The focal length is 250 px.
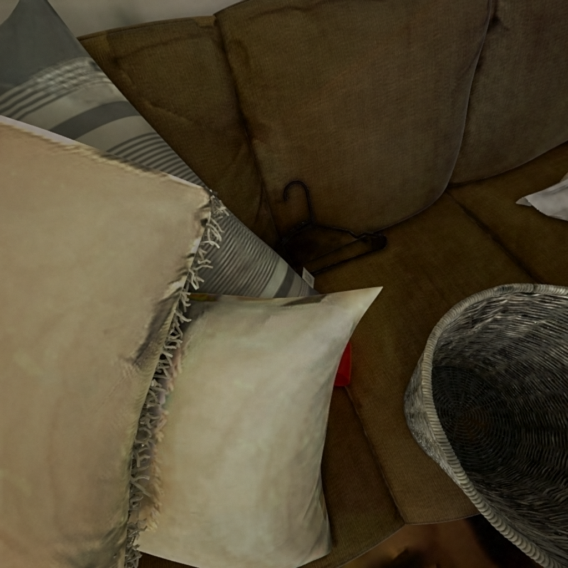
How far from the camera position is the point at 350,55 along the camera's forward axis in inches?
17.84

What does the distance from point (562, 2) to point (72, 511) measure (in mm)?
1064

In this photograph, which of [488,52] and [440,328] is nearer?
[440,328]

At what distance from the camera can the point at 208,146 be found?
464 mm

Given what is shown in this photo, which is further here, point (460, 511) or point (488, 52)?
point (488, 52)

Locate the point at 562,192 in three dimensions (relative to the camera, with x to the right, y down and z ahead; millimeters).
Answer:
(725, -239, 660)

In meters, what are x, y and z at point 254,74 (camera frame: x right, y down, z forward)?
(-0.052, -0.374, 0.451)

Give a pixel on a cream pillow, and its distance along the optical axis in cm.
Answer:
[76,362], 19.1 cm

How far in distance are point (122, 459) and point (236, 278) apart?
274 mm

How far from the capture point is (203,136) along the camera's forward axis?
1.494 feet

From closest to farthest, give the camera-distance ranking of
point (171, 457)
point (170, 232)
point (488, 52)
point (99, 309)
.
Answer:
point (99, 309) < point (170, 232) < point (171, 457) < point (488, 52)

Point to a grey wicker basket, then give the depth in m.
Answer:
(501,509), 0.299 m

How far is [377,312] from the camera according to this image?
1.931 feet

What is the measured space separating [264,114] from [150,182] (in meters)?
0.358

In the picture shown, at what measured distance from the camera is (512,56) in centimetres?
54.3

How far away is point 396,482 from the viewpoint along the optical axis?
45.8 cm

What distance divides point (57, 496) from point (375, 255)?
67.2cm

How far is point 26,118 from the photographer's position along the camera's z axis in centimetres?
29.7

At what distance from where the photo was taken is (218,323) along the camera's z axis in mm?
302

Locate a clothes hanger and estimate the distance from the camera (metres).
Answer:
(377, 242), 0.657 metres
